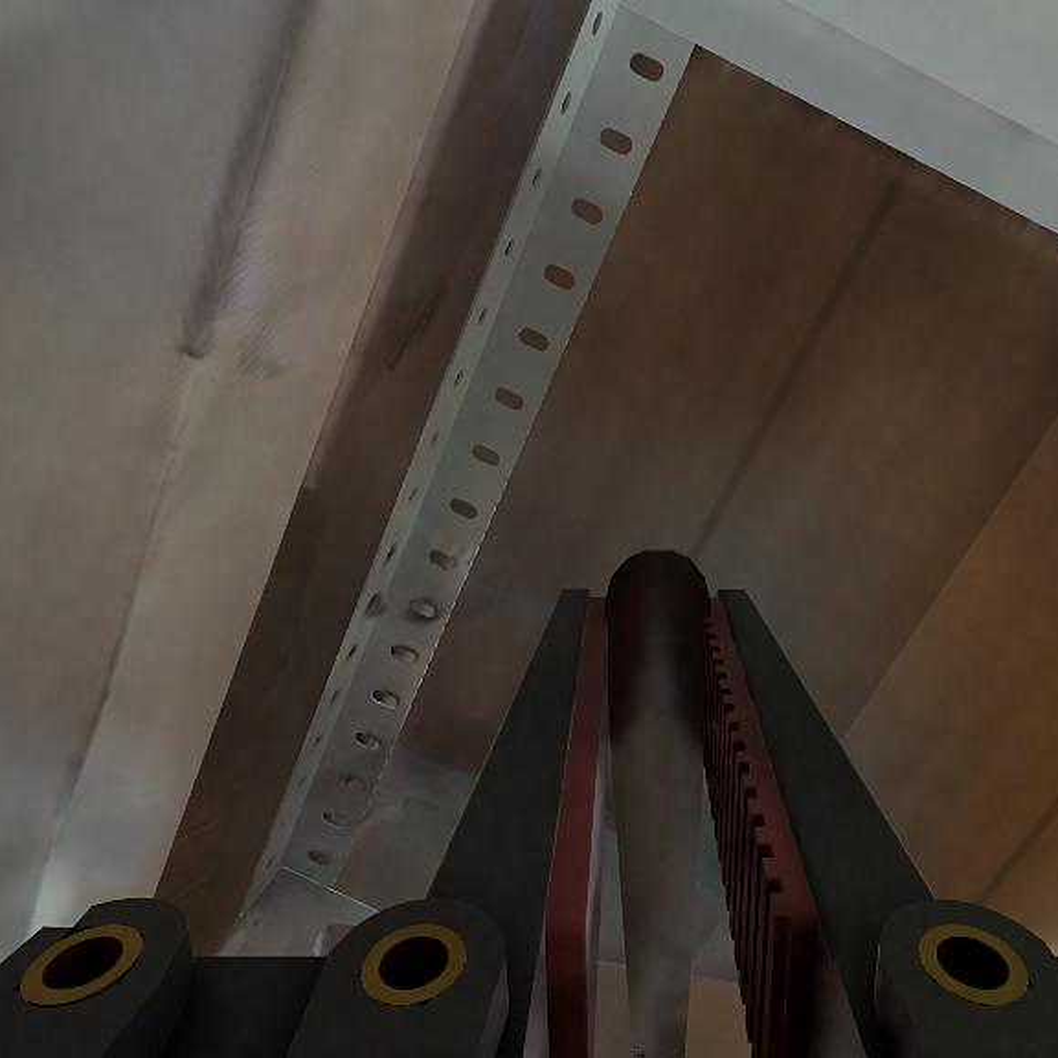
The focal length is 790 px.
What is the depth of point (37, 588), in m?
0.256
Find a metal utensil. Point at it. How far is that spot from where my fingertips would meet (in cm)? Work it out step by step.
Where the fingertips would meet: at (653, 664), depth ≈ 12.5 cm
Metal utensil: at (662, 893), depth ≈ 12.2 cm
Forward = object depth − fingertip depth = 12.2 − 12.5 = -0.3 cm
Right of the fingertips ≈ 0.1 cm
Down from the fingertips ≈ 3.5 cm
Distance = √(forward² + right² + down²) = √((-0.3)² + 0.1² + 3.5²) = 3.5 cm
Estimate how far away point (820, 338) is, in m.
0.310
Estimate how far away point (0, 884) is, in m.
0.294
